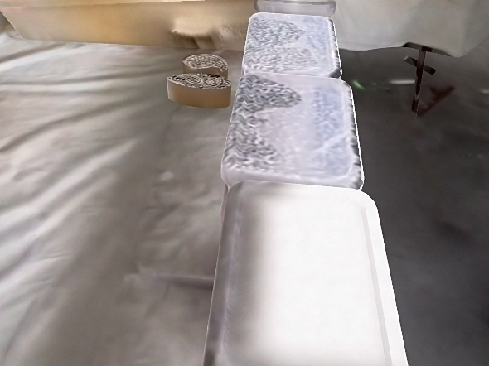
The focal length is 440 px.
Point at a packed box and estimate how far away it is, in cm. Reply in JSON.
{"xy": [305, 245], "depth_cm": 24.3}
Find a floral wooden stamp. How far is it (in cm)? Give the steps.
Pixel: (198, 83)
Opposite edges: (167, 87), (231, 93)
Size in pixels = √((231 - 167)² + (93 - 87)²) = 64 px
True size ≈ 8.4 cm
Depth = focal length · true size / size in pixels = 440 · 8.4 / 64 = 57.8 cm
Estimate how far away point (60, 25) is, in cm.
67.6
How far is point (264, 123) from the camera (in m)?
0.33
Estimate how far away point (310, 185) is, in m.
0.27
